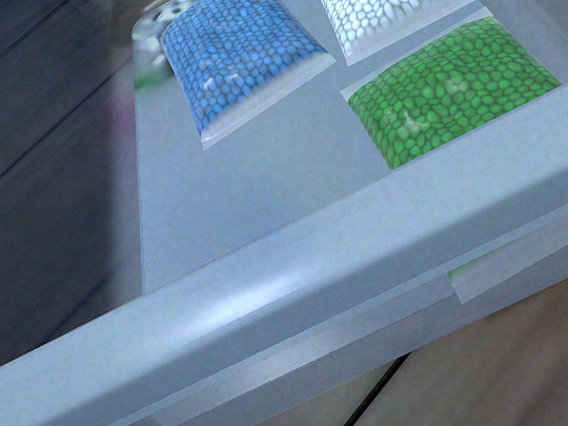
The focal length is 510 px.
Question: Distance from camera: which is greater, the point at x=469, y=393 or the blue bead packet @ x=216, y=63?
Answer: The blue bead packet @ x=216, y=63.

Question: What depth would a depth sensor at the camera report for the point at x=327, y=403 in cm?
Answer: 10.5 centimeters.

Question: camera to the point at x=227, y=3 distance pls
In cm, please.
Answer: 16.8 centimeters.

